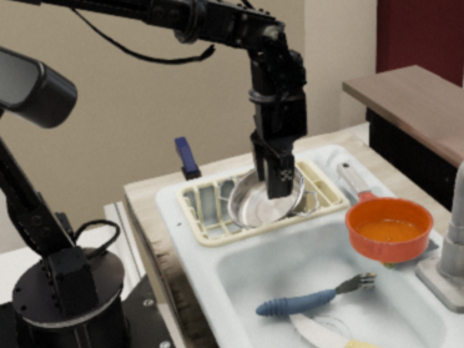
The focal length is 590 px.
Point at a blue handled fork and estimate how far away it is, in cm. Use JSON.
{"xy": [349, 285], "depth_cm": 64.7}
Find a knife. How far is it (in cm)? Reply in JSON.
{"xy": [311, 332], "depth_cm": 60.4}
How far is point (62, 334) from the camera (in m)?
0.53
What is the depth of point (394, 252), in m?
0.60
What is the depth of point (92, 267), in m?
0.57
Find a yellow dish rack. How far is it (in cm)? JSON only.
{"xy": [324, 187], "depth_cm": 74.5}
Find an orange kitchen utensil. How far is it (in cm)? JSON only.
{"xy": [369, 226], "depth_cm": 66.7}
